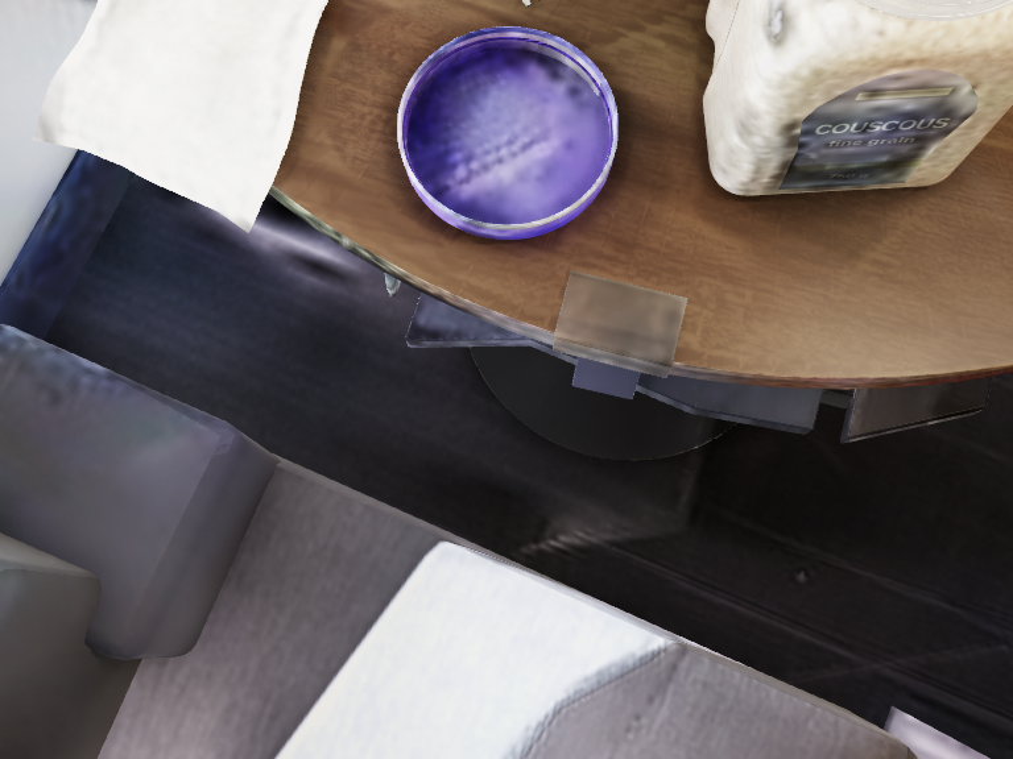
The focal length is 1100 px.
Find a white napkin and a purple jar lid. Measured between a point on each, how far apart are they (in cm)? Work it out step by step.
White napkin: pixel (230, 120), depth ≈ 47.3 cm
Purple jar lid: pixel (468, 136), depth ≈ 47.1 cm
Difference across the image ≈ 10.3 cm
Depth difference = 47.3 - 47.1 = 0.2 cm
Distance = sqrt(difference across the image^2 + depth difference^2) = sqrt(10.3^2 + 0.2^2) = 10.3 cm
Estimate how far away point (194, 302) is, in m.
1.591
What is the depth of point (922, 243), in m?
0.458
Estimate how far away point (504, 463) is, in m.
1.529
